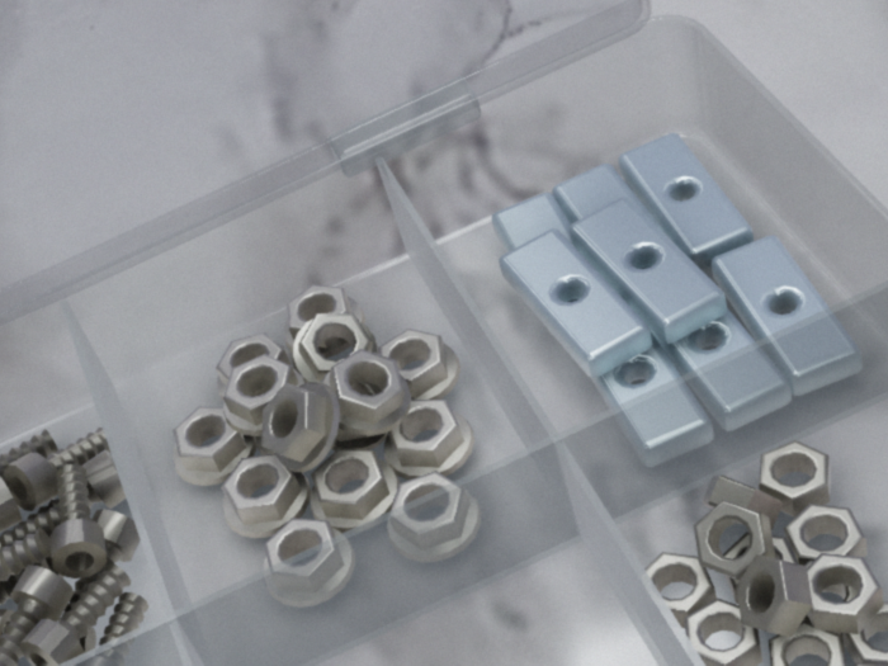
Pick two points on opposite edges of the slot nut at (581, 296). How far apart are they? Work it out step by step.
Actual size ≈ 1.0 cm
Opposite edges: (546, 327), (603, 278)
Size in pixels = sqrt((603 - 546)^2 + (327 - 278)^2) = 75 px
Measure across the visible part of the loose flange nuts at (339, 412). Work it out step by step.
Actual size ≈ 3.7 cm
Opposite edges: (224, 494), (442, 340)
Size in pixels = sqrt((442 - 224)^2 + (494 - 340)^2) = 267 px
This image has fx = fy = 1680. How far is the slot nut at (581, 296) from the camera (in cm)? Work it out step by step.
Distance from the camera = focal length * actual size / size in pixels = 1680 * 1.0 / 75 = 22.4 cm
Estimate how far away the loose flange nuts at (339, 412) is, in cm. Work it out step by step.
Distance from the camera = focal length * actual size / size in pixels = 1680 * 3.7 / 267 = 23.3 cm
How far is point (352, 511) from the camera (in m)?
0.218
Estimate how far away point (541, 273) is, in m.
0.229
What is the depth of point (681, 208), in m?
0.236
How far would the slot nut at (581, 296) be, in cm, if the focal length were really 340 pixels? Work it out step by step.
Distance from the camera = focal length * actual size / size in pixels = 340 * 1.0 / 75 = 4.5 cm
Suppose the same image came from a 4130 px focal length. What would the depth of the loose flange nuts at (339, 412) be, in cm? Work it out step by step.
Distance from the camera = focal length * actual size / size in pixels = 4130 * 3.7 / 267 = 57.2 cm
